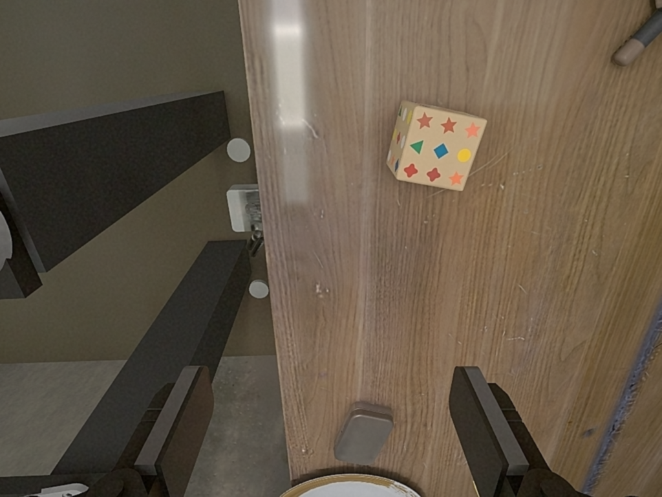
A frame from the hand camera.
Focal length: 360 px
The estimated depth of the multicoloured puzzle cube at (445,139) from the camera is 28.0 centimeters.
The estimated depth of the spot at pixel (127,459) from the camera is 9.6 centimeters.
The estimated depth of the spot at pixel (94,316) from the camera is 147.0 centimeters.
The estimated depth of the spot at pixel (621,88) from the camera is 32.0 centimeters.
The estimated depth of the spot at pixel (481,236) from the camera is 38.1 centimeters.
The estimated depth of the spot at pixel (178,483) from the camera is 10.1 centimeters.
